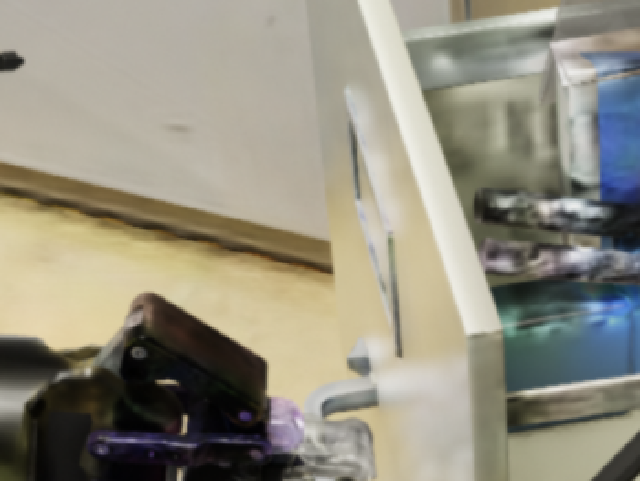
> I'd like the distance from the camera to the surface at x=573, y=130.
94.9 cm
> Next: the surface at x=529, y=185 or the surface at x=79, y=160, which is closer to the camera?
The surface at x=529, y=185
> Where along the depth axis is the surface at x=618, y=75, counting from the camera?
93.5 cm
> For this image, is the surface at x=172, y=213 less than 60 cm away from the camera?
Nope
